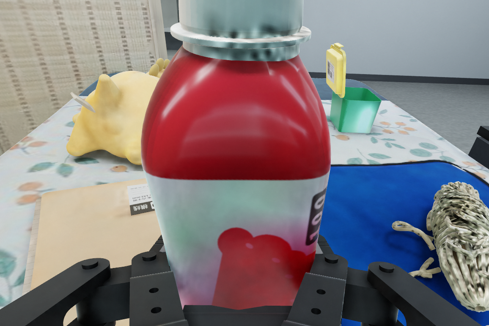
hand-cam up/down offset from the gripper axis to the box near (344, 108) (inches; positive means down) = -3
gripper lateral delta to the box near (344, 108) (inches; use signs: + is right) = +7
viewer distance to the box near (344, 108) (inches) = 21
